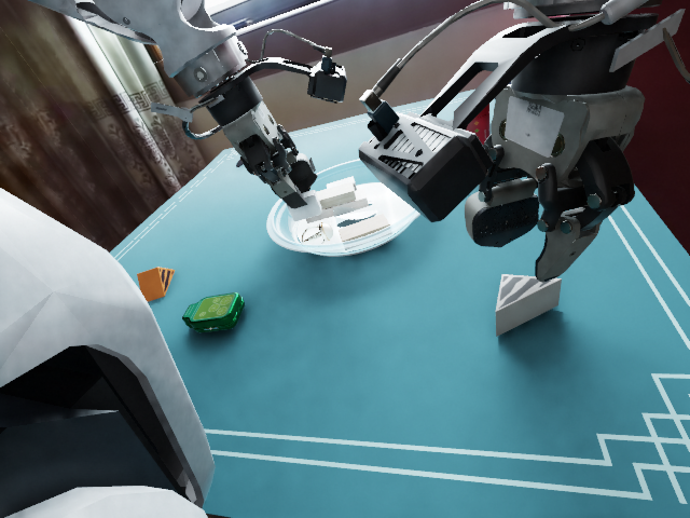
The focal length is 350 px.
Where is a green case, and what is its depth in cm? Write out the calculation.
Location: (231, 309)
Edges: (182, 318), (243, 309)
Size in pixels = √((243 − 182)² + (318 − 309)²) = 62 px
Real size ≈ 6.6 cm
Distance from the camera = focal length × real size / size in pixels = 350 × 6.6 / 62 = 37.3 cm
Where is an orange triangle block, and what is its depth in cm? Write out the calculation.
Location: (152, 287)
Edges: (153, 268), (162, 296)
Size in pixels = √((162 − 153)² + (296 − 268)²) = 29 px
Real size ≈ 4.0 cm
Distance from the camera = focal length × real size / size in pixels = 350 × 4.0 / 29 = 48.3 cm
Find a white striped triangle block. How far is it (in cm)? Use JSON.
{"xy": [510, 310], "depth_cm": 26.8}
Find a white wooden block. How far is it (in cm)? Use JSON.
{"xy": [359, 203], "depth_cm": 48.3}
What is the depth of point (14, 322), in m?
0.082
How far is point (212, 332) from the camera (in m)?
0.384
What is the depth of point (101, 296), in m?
0.115
